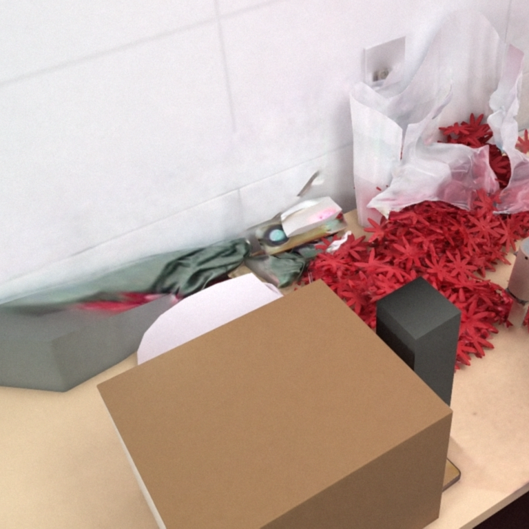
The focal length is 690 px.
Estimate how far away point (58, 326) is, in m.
1.01
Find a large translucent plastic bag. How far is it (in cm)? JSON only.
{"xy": [450, 65], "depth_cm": 125.8}
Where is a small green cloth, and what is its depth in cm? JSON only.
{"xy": [283, 275], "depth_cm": 117.9}
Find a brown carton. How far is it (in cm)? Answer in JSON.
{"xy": [209, 458], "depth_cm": 68.0}
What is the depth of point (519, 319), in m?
1.02
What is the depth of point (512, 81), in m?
1.20
